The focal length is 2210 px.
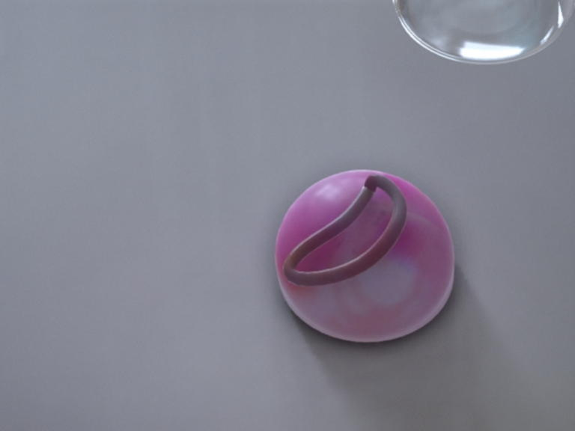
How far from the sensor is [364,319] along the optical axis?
0.566 m

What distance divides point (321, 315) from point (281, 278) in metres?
0.016

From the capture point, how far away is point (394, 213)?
55.8 centimetres

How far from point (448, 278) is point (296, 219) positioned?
0.043 meters

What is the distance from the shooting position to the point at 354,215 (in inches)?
22.16

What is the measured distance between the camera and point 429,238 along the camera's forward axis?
571mm

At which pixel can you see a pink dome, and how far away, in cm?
(332, 245), 56.6 cm

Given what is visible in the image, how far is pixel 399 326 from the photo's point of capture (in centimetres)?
57.0

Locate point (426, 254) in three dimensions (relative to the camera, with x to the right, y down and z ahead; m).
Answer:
(0.036, 0.010, 0.569)

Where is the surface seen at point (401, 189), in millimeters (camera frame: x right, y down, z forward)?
(30, -7, 577)

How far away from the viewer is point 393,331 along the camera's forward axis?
1.873 ft

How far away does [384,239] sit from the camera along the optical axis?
0.554 metres

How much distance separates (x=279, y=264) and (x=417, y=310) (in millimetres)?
38

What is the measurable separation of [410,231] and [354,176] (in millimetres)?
23

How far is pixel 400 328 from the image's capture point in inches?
22.48
